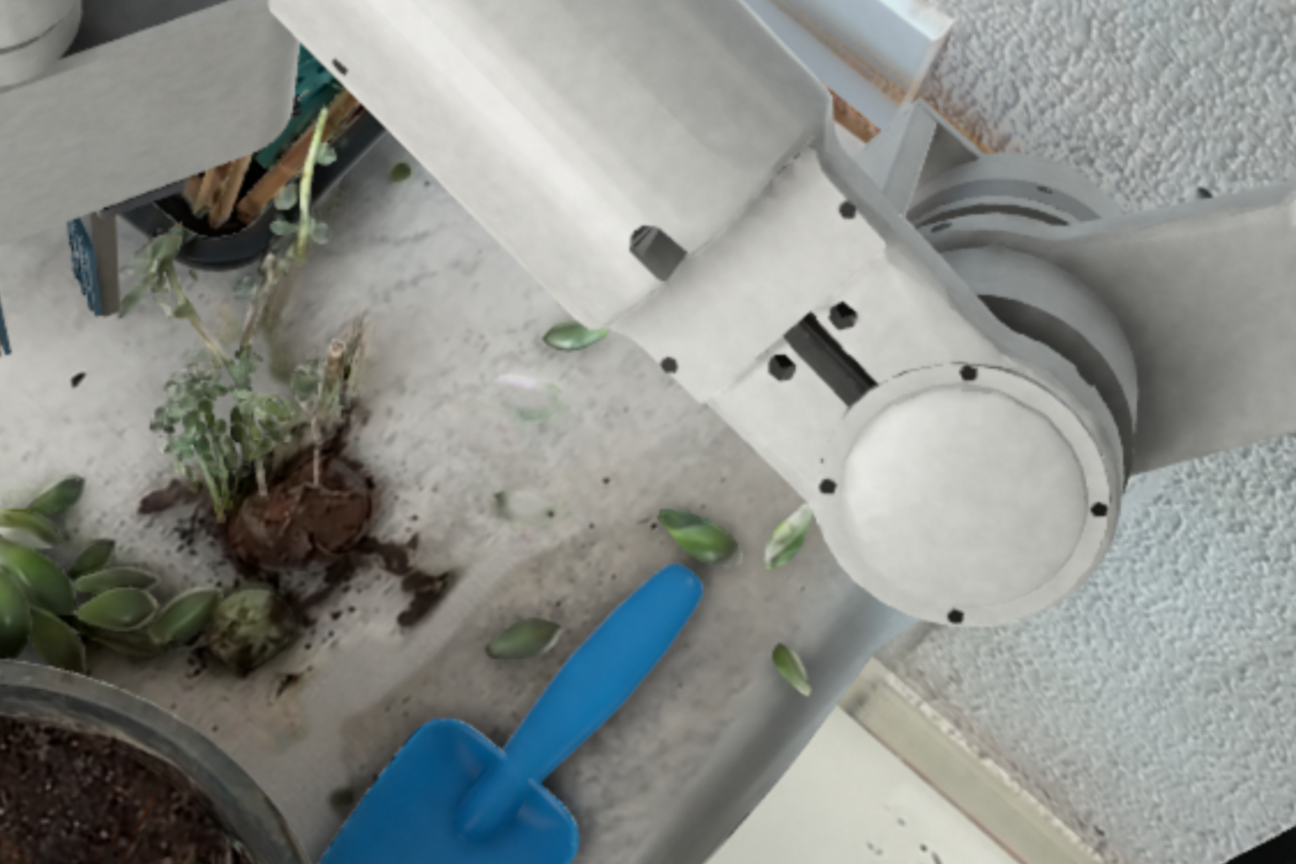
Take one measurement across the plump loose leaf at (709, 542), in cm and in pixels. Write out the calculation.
True size ~ 3.7 cm
Endpoints: (657, 516), (742, 559)
Size in the image = sqrt((742 - 657)**2 + (559 - 516)**2) = 95 px
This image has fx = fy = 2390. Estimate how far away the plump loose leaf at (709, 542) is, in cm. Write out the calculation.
Distance from the camera = focal length * true size / size in the image = 2390 * 3.7 / 95 = 93.1 cm
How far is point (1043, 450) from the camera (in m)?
0.493
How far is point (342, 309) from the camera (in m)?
0.943
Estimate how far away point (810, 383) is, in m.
0.501
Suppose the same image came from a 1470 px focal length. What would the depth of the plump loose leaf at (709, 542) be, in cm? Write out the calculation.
Distance from the camera = focal length * true size / size in the image = 1470 * 3.7 / 95 = 57.3 cm
